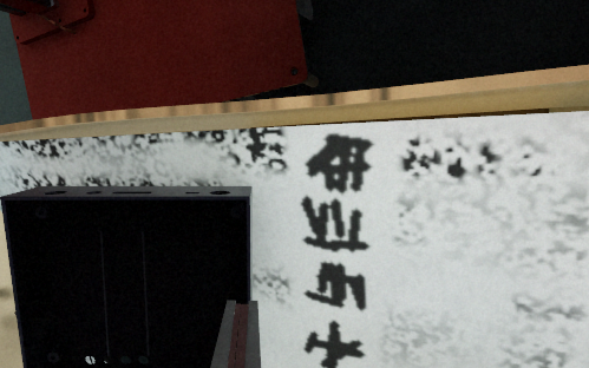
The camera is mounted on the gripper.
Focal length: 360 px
Pixel column 192, row 21 has a depth from the camera of 22.3 inches.
Measured from the camera, pixel column 303, row 197 is 7.3 inches away.
Of pixel column 465, row 175 and pixel column 217, row 157, the one farther from the camera is pixel column 217, row 157.
Pixel column 577, row 185 is at a depth of 6.1 inches.
Out of pixel column 105, row 211 and pixel column 547, row 133, the one further from the camera is pixel column 105, row 211.
Going straight from pixel column 105, row 211 to pixel column 465, row 175 covers 6.7 inches.
